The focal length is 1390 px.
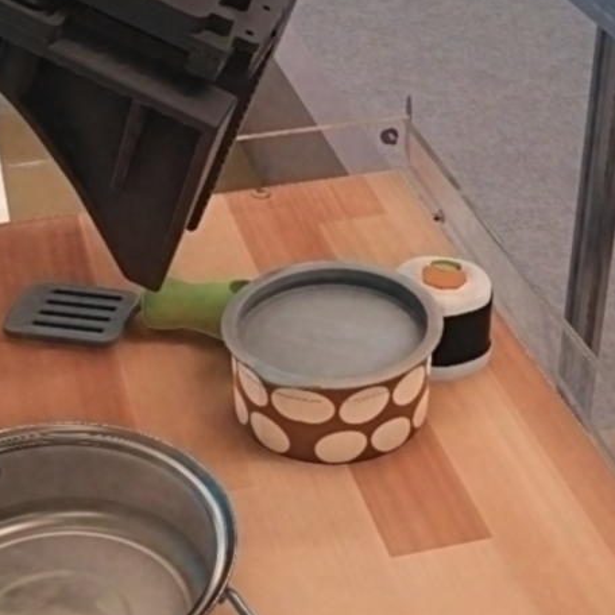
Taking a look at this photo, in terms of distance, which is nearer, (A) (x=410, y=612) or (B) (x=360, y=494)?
(A) (x=410, y=612)

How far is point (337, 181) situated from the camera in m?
0.571

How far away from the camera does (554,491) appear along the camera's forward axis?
1.348ft

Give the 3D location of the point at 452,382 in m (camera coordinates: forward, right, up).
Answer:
(0.456, 0.047, -0.024)

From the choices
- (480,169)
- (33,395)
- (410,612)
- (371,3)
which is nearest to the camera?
(410,612)

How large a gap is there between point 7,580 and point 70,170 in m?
0.122

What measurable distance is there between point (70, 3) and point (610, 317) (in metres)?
1.106

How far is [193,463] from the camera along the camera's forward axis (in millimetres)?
375

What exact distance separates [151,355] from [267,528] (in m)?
0.094

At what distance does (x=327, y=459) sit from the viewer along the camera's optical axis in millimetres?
419

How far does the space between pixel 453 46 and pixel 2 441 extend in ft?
5.589

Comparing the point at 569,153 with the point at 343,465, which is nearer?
the point at 343,465

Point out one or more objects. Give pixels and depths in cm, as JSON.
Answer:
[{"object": "small pot", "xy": [364, 331], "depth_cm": 43.4}]

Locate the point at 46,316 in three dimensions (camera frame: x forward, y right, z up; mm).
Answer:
(482, -90, -3)

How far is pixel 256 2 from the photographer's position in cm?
40.8

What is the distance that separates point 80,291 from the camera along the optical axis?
19.47 inches

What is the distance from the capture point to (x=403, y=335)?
432mm

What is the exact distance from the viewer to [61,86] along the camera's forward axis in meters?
0.406
